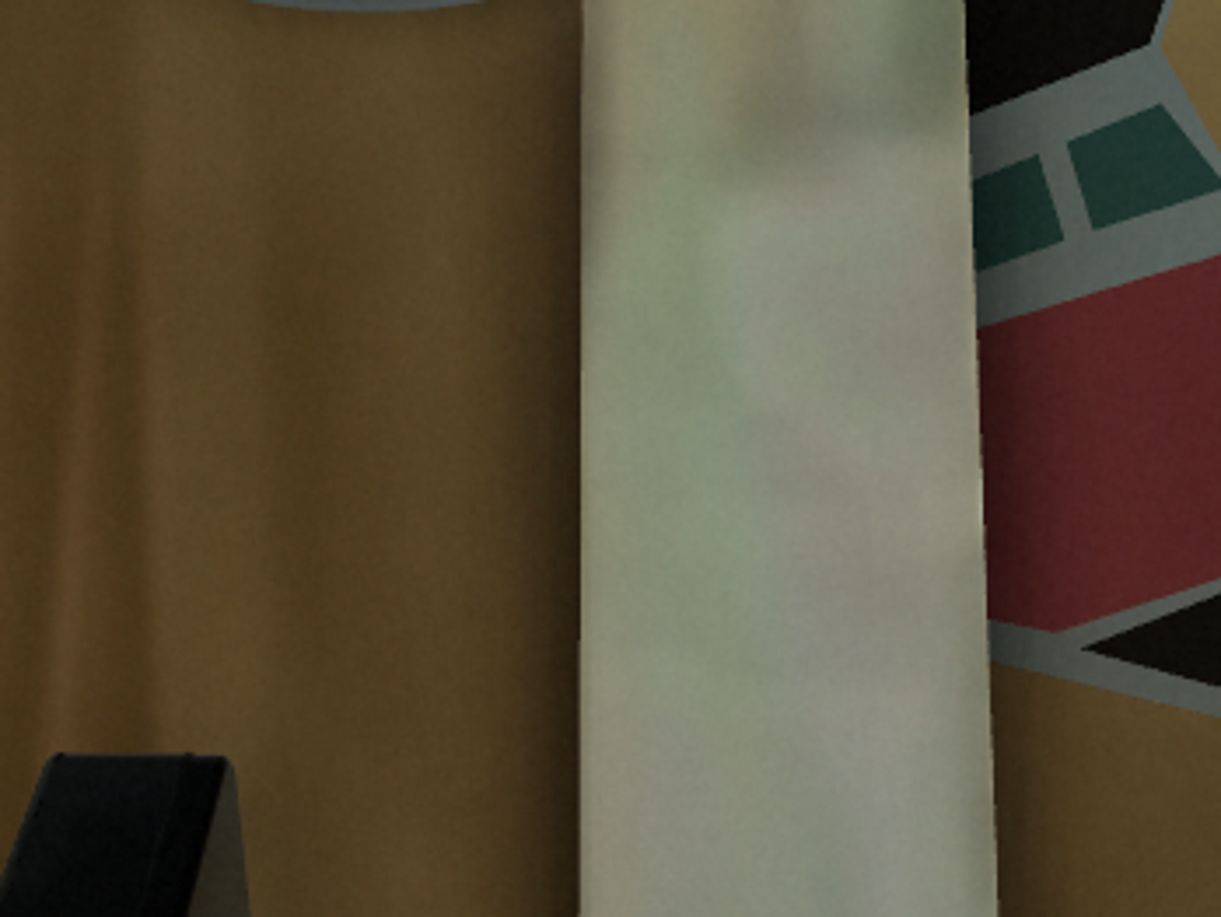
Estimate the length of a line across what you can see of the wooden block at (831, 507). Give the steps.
Real span ≈ 2.5 cm
Opposite edges: (581, 507), (983, 507)
Span in pixels = 983 - 581 = 402 px
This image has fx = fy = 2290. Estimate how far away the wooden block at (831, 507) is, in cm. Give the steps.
Distance = focal length * real span / span in pixels = 2290 * 2.5 / 402 = 14.2 cm
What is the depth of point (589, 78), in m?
0.151
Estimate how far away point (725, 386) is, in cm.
14.6
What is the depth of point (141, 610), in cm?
15.8
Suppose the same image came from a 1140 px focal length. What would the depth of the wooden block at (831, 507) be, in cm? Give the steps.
Distance = focal length * real span / span in pixels = 1140 * 2.5 / 402 = 7.1 cm
